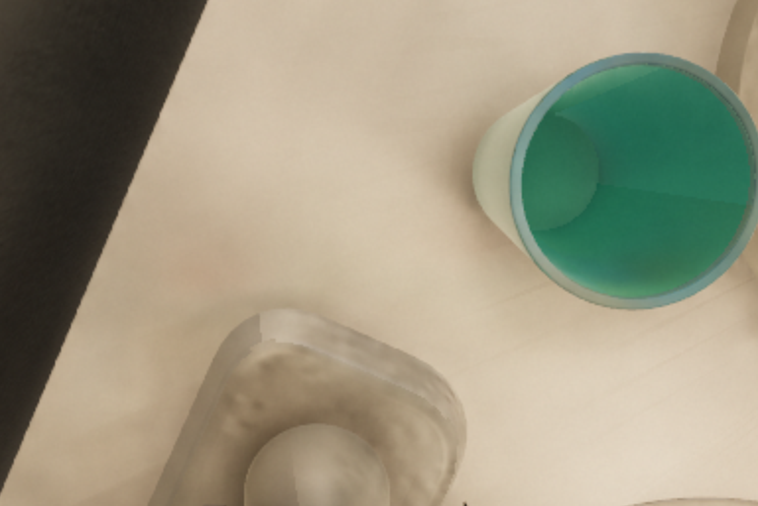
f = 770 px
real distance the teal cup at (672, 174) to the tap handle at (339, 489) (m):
0.084
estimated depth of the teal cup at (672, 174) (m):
0.143
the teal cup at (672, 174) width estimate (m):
0.040
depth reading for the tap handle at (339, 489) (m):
0.139
